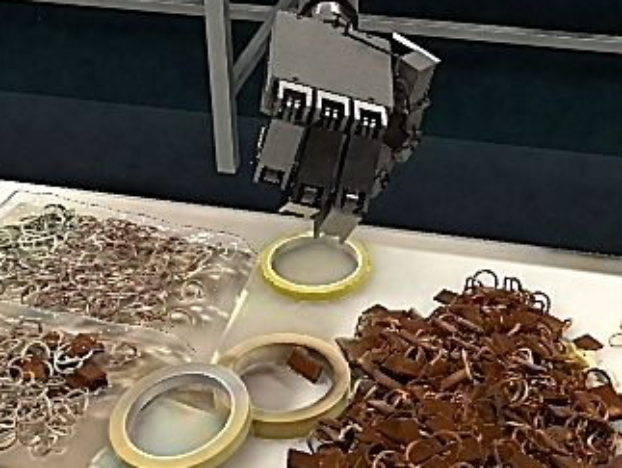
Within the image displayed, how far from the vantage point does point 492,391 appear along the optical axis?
2.540 feet

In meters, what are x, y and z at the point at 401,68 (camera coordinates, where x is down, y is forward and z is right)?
(-0.130, 0.938, 0.072)

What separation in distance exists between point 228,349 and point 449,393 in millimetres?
199

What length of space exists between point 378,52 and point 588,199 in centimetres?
162.1

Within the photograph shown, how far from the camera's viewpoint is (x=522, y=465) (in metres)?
0.729

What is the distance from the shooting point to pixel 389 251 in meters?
1.007

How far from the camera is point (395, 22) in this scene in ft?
9.161

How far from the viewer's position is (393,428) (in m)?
0.758

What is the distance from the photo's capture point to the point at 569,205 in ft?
8.069

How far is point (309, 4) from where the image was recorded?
0.989 meters

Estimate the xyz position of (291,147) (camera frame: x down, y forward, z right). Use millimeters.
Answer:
(-64, 874, -14)

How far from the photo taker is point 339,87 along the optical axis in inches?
34.99

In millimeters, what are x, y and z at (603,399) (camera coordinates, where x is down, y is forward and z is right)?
(116, 814, 205)

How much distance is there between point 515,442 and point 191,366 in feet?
0.788

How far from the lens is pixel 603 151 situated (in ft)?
8.683
